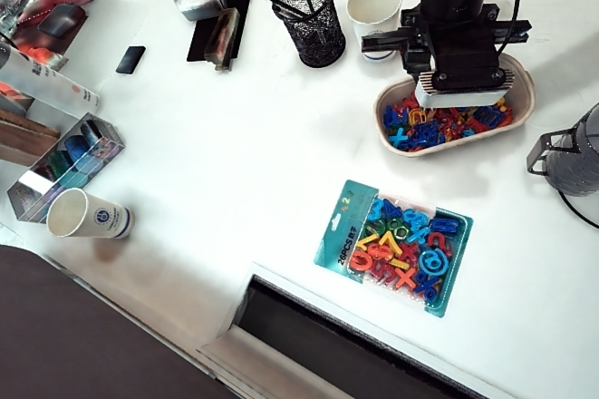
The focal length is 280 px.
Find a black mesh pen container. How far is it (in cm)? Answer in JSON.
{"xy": [325, 58], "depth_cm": 45.9}
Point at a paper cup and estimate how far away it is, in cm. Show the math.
Location: (91, 218)
Edge pixels: (90, 237), (91, 194)
Span in the image = sqrt((91 - 90)^2 + (237 - 194)^2) = 43 px
Physical span ≈ 6.5 cm
Depth = focal length * physical span / span in the image = 280 * 6.5 / 43 = 42.3 cm
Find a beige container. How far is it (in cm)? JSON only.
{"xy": [518, 102], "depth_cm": 35.3}
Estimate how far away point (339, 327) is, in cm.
36.5
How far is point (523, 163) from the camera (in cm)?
36.3
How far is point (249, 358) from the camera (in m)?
0.366
